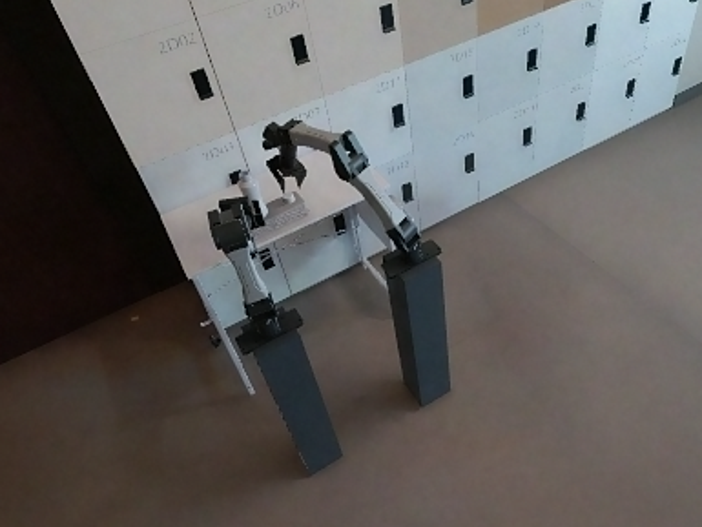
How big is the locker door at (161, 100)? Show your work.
True span ≈ 42.6 cm
Edge pixels: (136, 36), (181, 151)
Apparent span = sqrt((181 - 136)^2 + (151 - 36)^2) = 123 px
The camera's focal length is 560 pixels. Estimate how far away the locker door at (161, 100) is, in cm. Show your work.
Distance = focal length * true span / apparent span = 560 * 42.6 / 123 = 194.0 cm
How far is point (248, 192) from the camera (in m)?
1.876
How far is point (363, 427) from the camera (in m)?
2.216
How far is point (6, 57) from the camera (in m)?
2.032
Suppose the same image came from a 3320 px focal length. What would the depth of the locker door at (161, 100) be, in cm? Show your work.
Distance = focal length * true span / apparent span = 3320 * 42.6 / 123 = 1149.9 cm
